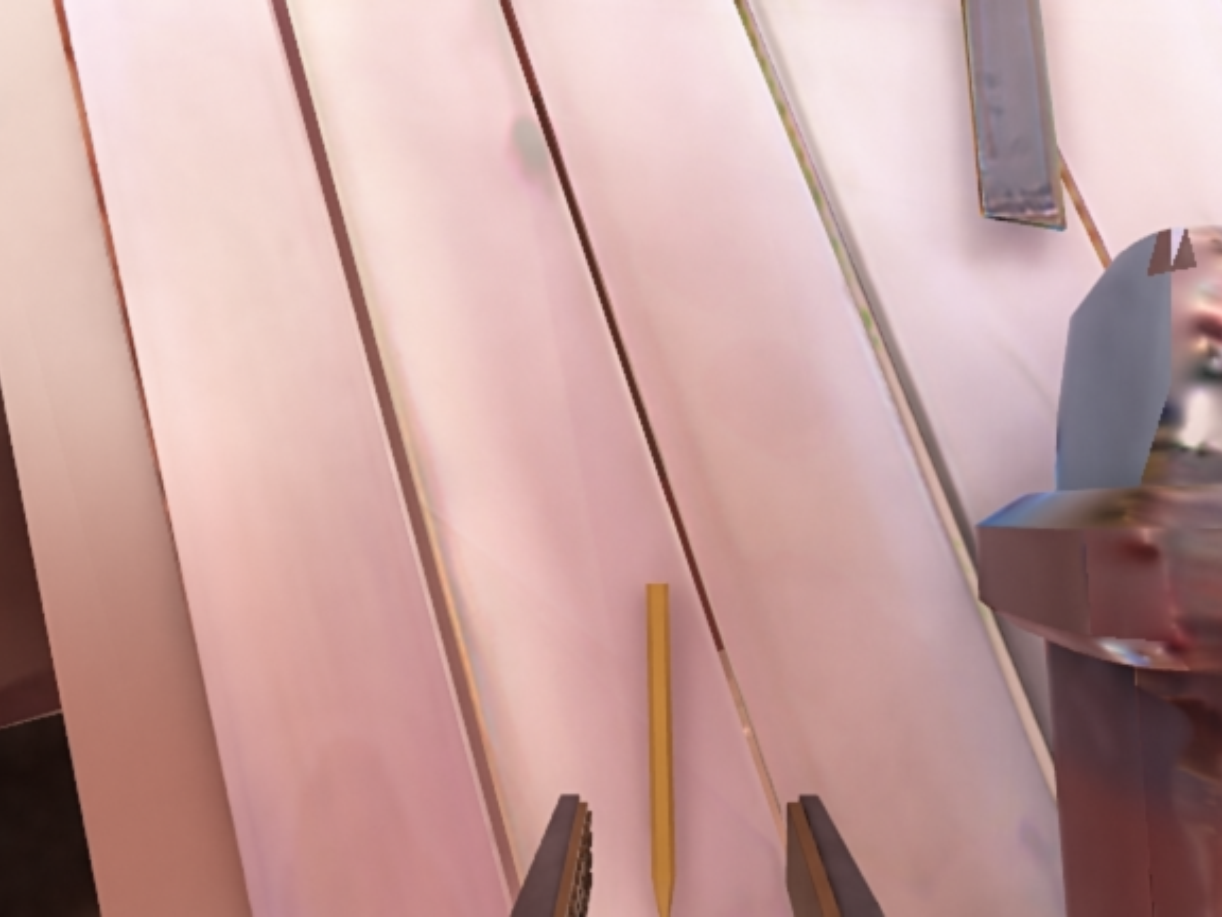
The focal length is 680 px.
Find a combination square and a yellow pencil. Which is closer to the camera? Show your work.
Combination square: pixel (1017, 75), depth ≈ 21.0 cm
Yellow pencil: pixel (665, 879), depth ≈ 17.6 cm
Comparison: 17.6 < 21.0
Closer to the camera: yellow pencil
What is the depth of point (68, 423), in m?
0.214
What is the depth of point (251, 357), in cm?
21.1
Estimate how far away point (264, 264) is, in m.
0.216
